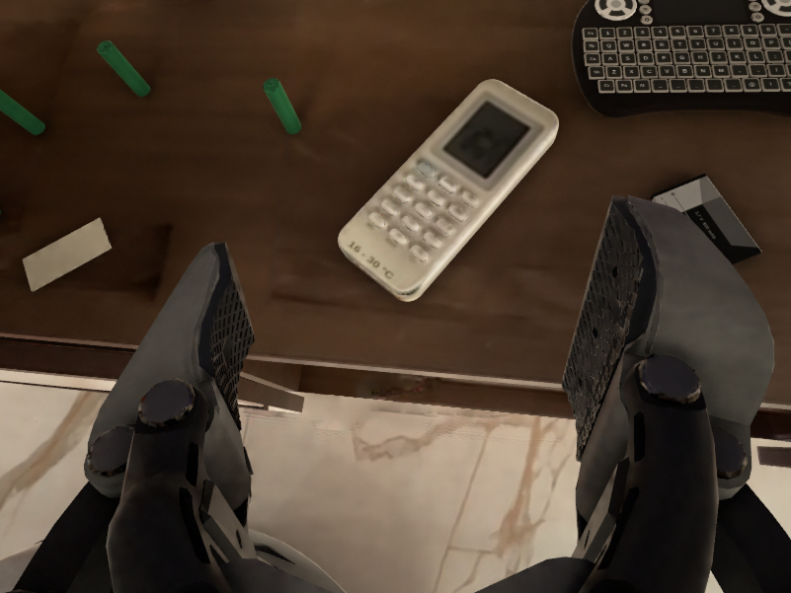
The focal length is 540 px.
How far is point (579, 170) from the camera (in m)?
0.310
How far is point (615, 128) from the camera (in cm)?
31.8
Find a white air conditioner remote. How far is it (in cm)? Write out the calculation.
Pixel: (424, 240)
Endpoints: (369, 276), (526, 95)
Size in pixels = √((526 - 369)² + (276 - 95)²) = 240 px
Physical size ≈ 13.6 cm
Distance = focal length · physical size / size in pixels = 540 · 13.6 / 240 = 30.6 cm
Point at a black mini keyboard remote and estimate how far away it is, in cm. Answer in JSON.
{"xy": [651, 56], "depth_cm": 31.0}
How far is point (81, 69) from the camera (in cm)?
38.2
